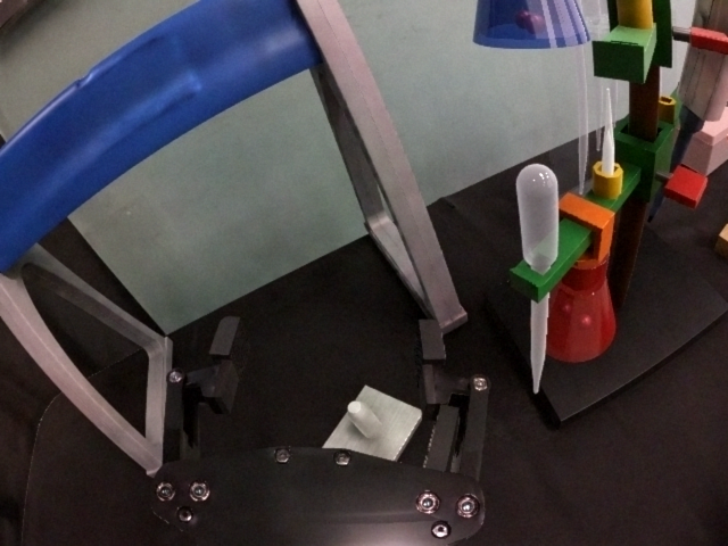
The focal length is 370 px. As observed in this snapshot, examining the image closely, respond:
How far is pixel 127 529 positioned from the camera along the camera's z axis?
0.227 meters

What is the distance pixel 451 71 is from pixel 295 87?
11.41 inches

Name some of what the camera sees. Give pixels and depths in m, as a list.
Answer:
- green block (646,19): 0.081 m

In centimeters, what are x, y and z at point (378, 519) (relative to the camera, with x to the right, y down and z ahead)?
(0.3, 6.0, 7.7)

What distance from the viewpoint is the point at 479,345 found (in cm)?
26.6

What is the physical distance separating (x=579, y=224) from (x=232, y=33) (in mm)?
199

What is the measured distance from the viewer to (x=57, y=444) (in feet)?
1.058

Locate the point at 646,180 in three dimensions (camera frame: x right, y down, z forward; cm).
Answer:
(13.8, -4.5, 14.2)

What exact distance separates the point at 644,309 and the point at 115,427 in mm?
407

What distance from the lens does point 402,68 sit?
1.910 feet

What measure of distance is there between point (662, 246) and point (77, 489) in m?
0.612

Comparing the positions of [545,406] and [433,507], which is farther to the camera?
[545,406]

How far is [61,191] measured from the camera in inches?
6.67

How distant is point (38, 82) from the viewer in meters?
0.369

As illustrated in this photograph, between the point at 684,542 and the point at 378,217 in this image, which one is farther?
the point at 378,217

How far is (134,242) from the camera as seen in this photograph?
1.967 ft

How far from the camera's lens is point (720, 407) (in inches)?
6.12

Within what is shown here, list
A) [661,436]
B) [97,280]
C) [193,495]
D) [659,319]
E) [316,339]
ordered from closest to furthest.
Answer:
[193,495] → [661,436] → [659,319] → [316,339] → [97,280]
